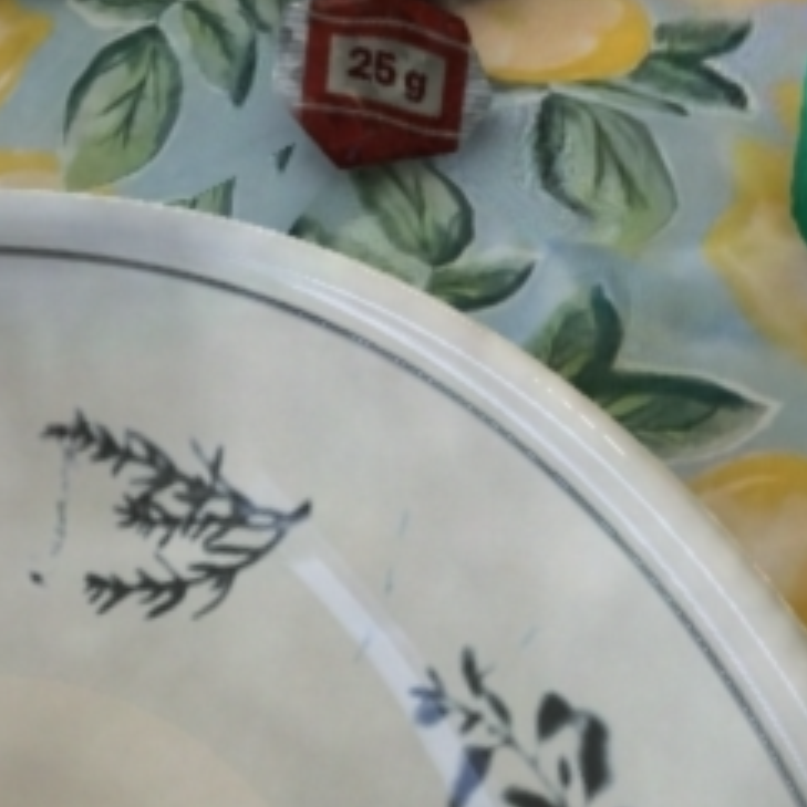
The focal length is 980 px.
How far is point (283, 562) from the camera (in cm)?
19.3
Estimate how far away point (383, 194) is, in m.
0.291
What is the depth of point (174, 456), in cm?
19.9
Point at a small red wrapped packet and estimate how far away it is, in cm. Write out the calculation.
Pixel: (413, 81)
Edge pixels: (272, 89), (477, 56)
Apparent span = √((477 - 272)² + (89 - 56)²) = 208 px
Actual span ≈ 6.2 cm
Distance from the camera = focal length × actual span / apparent span = 980 × 6.2 / 208 = 29.2 cm
